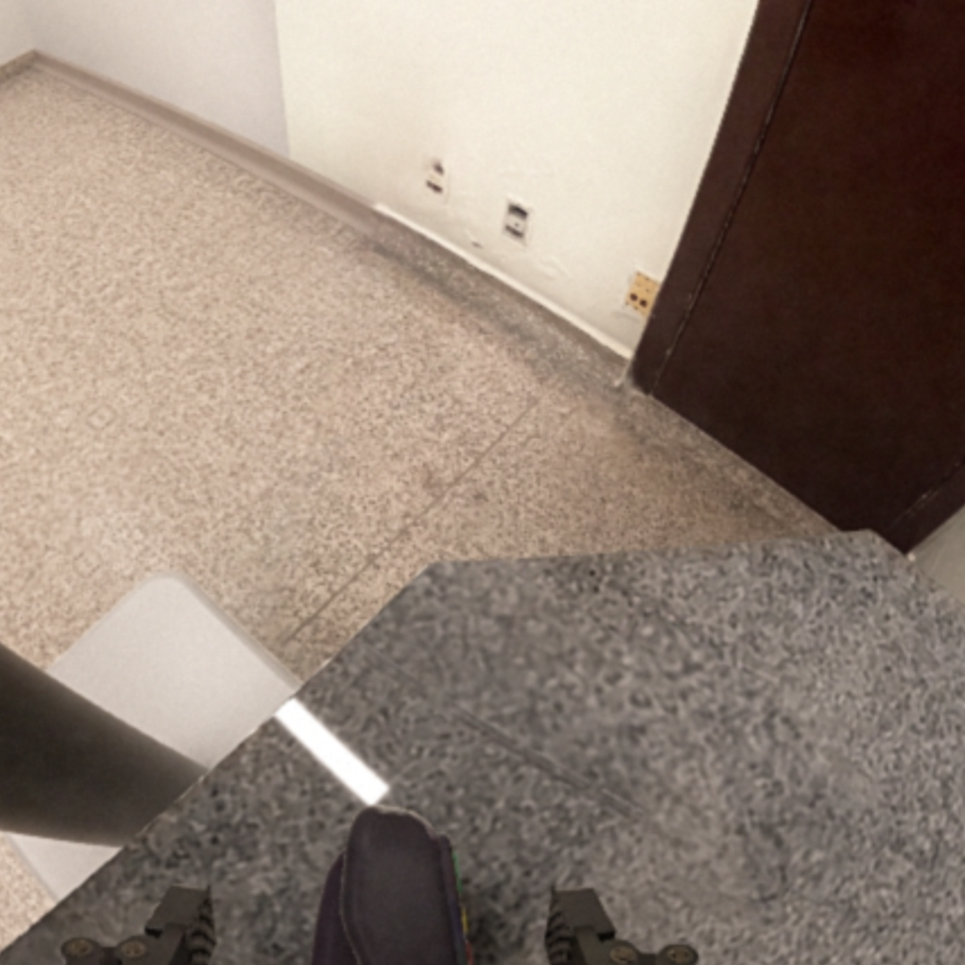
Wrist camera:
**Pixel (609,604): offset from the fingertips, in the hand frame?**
7.6 centimeters right, then 4.9 centimeters up, then 9.9 centimeters forward.

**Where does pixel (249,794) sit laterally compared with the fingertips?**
4.1 centimeters left.

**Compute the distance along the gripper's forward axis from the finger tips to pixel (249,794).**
6.6 centimeters.

